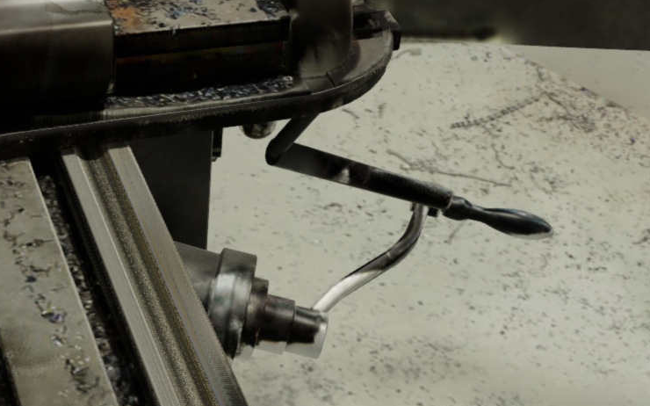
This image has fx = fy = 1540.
Work out how far the crank handle seen at (524,226) is from the camera's viewpoint. Tell me briefly.

Maybe 133.7 centimetres.

Let me know the depth of point (421,214). Tell me briefly.

About 130.9 centimetres from the camera.

How far into the scene is point (498,225), counting from the camera? Tell me briefly.

About 133.9 centimetres from the camera.

Would you say point (230,325) or point (8,218) is farther from the camera? Answer in a sentence.

Point (230,325) is more distant.

Figure out whether point (189,366) or point (224,83) is nearer the camera. Tell me briefly.

point (189,366)

Find the depth of point (315,83). Answer in a sentence.

It's roughly 94.8 centimetres from the lens.

